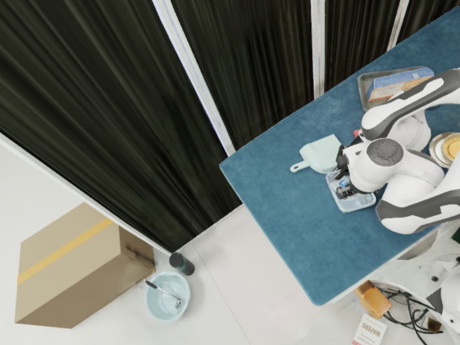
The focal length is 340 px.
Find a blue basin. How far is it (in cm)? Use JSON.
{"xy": [169, 308], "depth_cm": 181.3}
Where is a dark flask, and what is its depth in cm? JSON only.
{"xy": [182, 263], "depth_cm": 169.7}
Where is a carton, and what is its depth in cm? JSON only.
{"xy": [81, 260], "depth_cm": 159.0}
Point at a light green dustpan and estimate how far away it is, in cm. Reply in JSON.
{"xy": [326, 155], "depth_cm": 120.4}
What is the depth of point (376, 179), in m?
0.788
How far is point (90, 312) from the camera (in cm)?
186.3
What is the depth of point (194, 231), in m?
1.783
